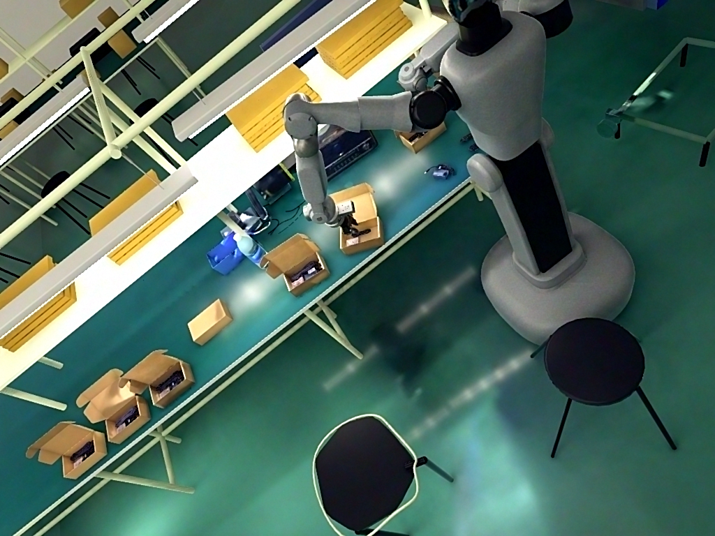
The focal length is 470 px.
Answer this for the image: the surface at x=58, y=495 closer to the camera than the stool at x=594, y=345? no
From where this photo was taken, how far away is the surface at x=491, y=448? [meters] About 1.99 metres from the camera.
What is the distance between the small closed carton at x=222, y=315 and the surface at x=581, y=115, measured point to point? [meters] ~2.22 metres
how far away is the brown cardboard box at x=77, y=436 from the camera in this shot
[meters] Estimated at 1.89 metres.
If I'm looking through this camera, how far away is the small closed carton at x=222, y=315? [meters] The camera is 1.93 metres from the small closed carton at x=222, y=315.
The surface at x=581, y=115 is how far from the camera? [meters] Around 2.64 metres.
Straight-line distance, the stool at x=594, y=345 to the brown cardboard box at x=77, y=436? [meters] About 1.99 metres, straight-line.
